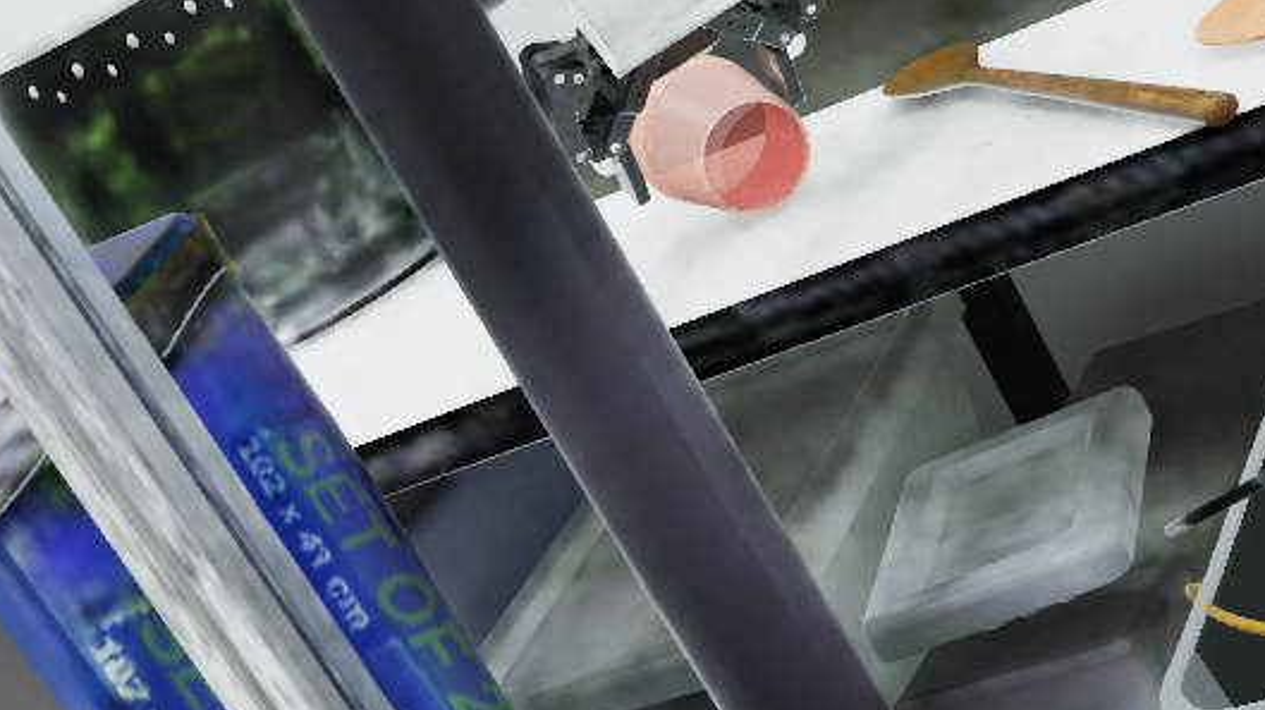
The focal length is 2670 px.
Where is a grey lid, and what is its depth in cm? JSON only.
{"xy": [995, 565], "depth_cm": 134.1}
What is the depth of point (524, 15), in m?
1.443
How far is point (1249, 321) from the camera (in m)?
1.569
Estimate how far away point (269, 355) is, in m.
1.205
